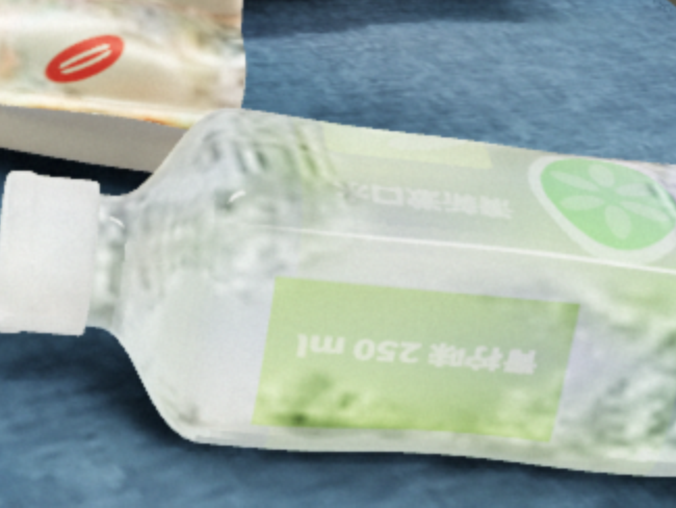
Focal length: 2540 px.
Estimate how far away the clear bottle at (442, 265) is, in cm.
51.4
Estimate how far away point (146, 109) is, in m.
0.58
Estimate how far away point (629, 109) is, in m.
0.70
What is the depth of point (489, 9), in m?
0.74
